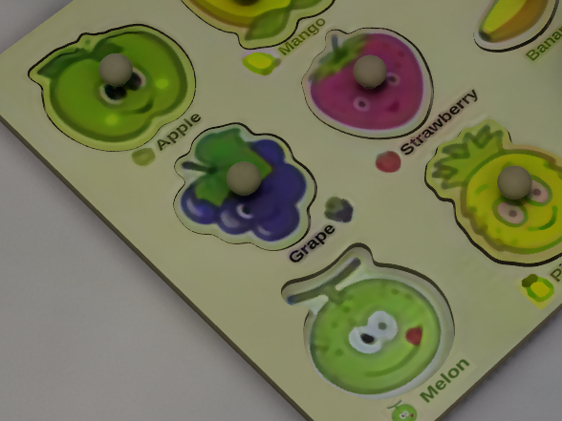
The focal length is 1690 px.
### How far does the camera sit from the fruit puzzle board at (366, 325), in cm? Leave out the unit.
61.1

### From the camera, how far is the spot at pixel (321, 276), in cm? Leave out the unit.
62.1

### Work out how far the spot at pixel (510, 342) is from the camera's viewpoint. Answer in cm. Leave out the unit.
60.3

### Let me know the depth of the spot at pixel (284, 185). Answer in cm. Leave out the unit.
63.4

